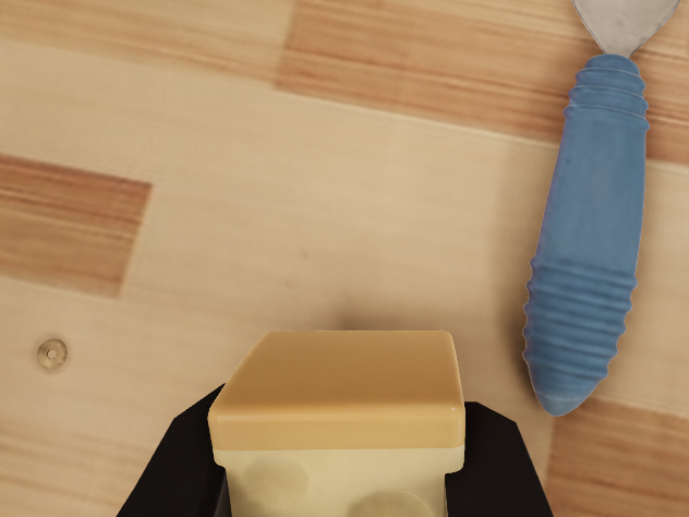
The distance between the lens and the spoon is 13.9 cm.
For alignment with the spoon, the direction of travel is right.
